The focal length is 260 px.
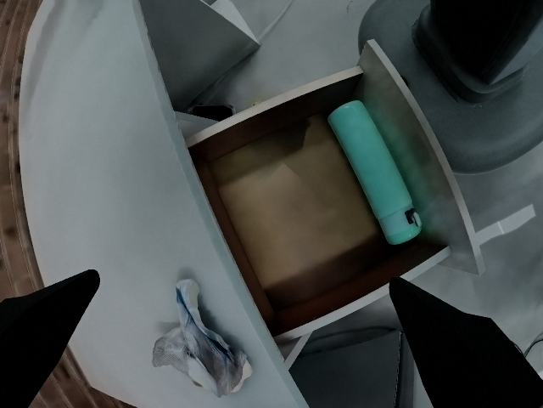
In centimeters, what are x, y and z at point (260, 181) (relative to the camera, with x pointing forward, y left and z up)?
(42.8, 1.8, 3.7)

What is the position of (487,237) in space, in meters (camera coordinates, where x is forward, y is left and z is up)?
(0.643, -0.709, -0.110)

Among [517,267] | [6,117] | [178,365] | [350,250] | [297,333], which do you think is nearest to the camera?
[178,365]

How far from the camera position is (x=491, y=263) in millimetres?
638

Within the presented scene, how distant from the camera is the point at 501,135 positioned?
40.6 centimetres

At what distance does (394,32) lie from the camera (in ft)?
1.580

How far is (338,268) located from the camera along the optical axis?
1.345 ft

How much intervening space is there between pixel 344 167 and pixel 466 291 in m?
0.709

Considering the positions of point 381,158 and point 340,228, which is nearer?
point 381,158

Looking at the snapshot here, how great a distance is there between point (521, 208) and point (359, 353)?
2.479ft

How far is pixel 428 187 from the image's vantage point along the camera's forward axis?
1.013 feet

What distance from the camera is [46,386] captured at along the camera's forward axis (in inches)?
13.00

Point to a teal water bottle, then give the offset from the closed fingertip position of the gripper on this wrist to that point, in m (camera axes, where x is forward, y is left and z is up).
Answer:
[387, 207], offset (0.269, -0.182, 0.017)

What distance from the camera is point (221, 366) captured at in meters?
0.159

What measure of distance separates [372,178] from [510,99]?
444mm

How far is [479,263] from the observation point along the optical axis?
24.9 centimetres

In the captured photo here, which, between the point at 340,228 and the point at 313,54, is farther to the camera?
the point at 313,54

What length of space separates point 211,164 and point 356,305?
318 mm
